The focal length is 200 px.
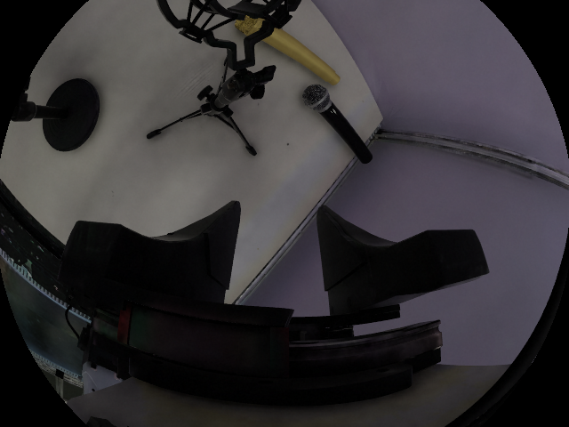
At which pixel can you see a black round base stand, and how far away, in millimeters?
(76,132), 157 millimeters

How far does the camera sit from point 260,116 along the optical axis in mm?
319

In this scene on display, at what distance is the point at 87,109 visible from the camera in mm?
157

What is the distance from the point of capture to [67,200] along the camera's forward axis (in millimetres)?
187

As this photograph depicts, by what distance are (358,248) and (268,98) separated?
1.076ft

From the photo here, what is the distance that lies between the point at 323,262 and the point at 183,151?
270 millimetres

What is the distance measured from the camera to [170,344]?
0.074 ft

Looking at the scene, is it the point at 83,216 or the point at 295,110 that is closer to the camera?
the point at 83,216

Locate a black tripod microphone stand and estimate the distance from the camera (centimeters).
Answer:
[241,79], 12.0 centimeters

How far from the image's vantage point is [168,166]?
0.892 feet

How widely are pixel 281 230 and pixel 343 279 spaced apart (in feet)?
1.095

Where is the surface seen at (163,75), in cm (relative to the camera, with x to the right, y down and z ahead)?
(-18.6, -21.2, 21.4)

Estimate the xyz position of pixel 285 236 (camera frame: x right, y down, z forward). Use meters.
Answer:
(0.003, 0.049, 0.432)

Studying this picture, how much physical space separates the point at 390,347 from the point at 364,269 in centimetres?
4.0

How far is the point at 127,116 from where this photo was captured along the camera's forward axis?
0.211m

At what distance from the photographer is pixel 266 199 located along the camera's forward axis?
379 mm

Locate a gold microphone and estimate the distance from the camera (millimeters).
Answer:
(305, 58), 283 millimeters

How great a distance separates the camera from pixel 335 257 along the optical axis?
9.7cm

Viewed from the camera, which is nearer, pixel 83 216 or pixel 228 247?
pixel 228 247

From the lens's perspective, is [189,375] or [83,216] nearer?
[189,375]
